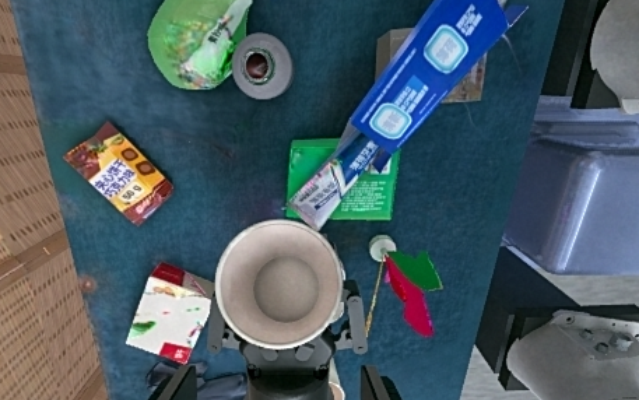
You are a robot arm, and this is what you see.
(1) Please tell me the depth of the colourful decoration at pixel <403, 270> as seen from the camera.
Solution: 44.8 centimetres
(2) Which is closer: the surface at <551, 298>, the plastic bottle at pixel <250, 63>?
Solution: the plastic bottle at pixel <250, 63>
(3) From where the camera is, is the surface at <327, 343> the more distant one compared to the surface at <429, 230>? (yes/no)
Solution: no
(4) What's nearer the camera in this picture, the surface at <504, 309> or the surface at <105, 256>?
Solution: the surface at <105, 256>
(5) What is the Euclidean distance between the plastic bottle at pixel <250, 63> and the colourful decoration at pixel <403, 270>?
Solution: 32.1 centimetres
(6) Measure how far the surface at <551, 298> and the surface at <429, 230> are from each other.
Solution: 31.8 centimetres
